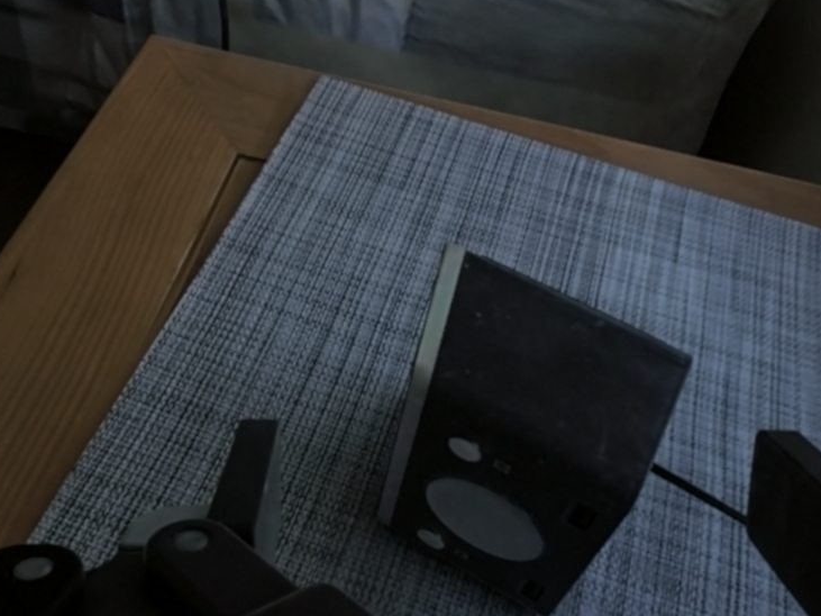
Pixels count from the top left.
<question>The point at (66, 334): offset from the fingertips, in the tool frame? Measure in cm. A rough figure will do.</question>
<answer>Move the gripper 15 centimeters left, 4 centimeters down and 18 centimeters forward.</answer>
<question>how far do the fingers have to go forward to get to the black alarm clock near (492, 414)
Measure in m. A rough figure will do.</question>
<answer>Roughly 0.07 meters ahead of the tips.</answer>
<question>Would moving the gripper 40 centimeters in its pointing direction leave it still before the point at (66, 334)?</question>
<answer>No</answer>
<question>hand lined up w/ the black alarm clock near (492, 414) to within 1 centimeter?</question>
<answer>No</answer>
